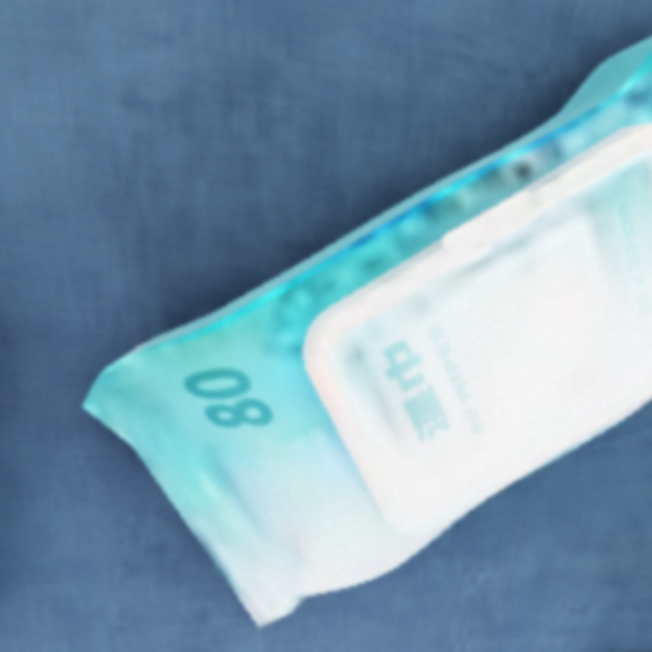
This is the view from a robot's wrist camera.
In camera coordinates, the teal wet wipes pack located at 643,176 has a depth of 6 inches.
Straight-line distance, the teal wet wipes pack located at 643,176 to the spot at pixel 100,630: 8 inches.
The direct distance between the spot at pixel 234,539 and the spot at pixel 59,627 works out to 3 inches.
